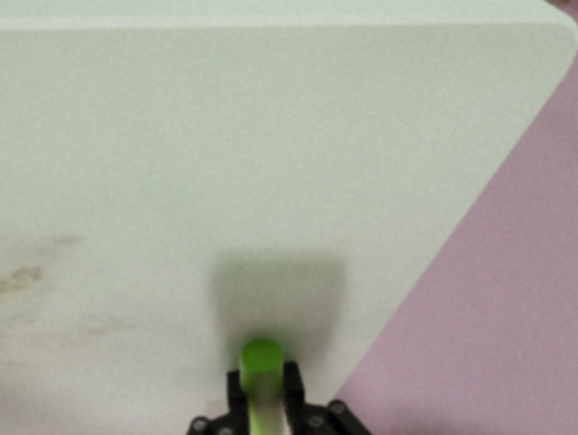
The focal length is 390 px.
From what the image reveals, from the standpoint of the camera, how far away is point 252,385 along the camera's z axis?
0.142 metres

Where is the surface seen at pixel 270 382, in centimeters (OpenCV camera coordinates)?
(-0.7, 6.1, 14.2)

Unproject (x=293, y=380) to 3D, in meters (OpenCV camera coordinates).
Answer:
(0.002, 0.067, 0.157)

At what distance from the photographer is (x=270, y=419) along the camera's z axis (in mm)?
173

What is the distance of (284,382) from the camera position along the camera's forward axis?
15.6 cm

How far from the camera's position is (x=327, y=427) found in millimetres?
135

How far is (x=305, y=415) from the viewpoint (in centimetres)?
14.3

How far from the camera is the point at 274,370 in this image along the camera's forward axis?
0.444 feet

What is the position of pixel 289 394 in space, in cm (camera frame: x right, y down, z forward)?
(0.0, 7.0, 15.2)

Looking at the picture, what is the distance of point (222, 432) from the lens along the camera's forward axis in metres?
0.133

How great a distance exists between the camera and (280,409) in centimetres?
17.0

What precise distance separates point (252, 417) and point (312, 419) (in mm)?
45

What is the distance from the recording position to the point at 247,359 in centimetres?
13.6
